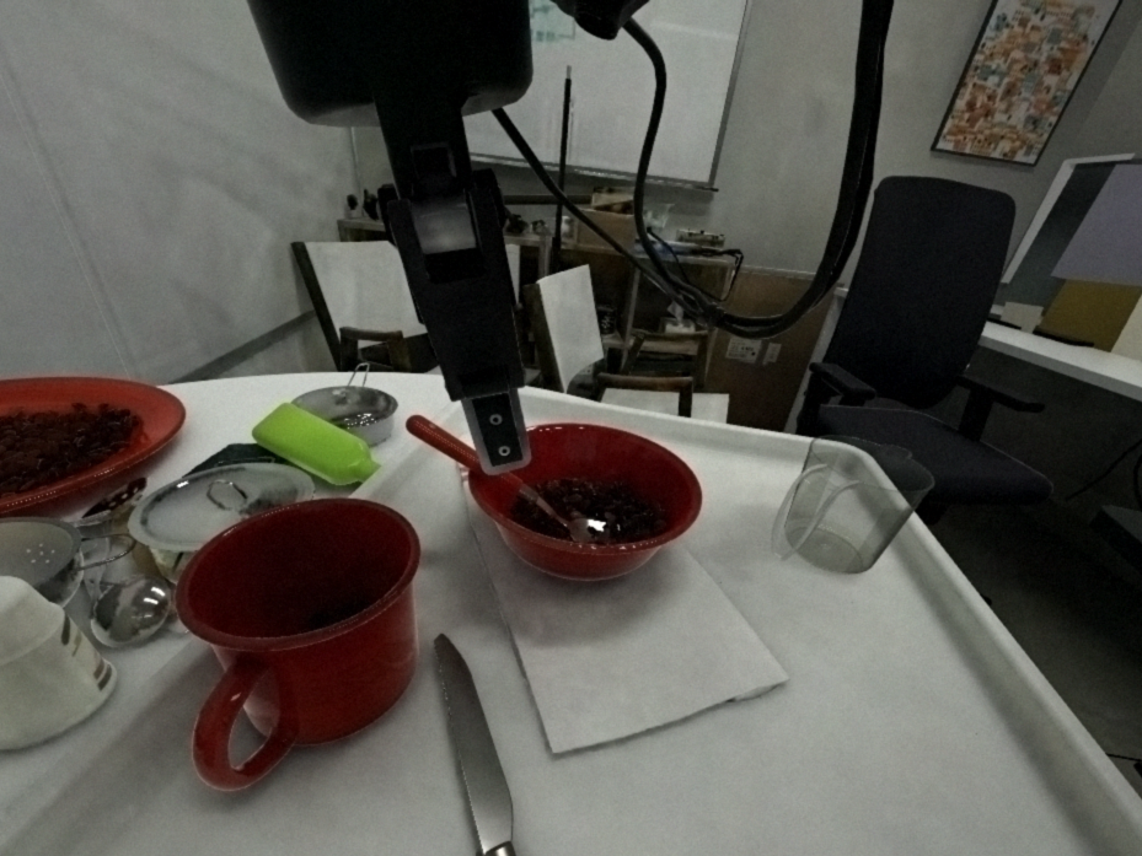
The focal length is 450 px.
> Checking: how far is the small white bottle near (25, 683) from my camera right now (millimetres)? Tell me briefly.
Its depth is about 190 mm.
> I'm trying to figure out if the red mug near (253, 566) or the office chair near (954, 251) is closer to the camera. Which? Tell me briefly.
The red mug.
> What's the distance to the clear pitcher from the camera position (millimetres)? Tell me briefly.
It's roughly 314 mm from the lens.
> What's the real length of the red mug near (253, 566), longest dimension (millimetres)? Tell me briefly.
close to 112 mm
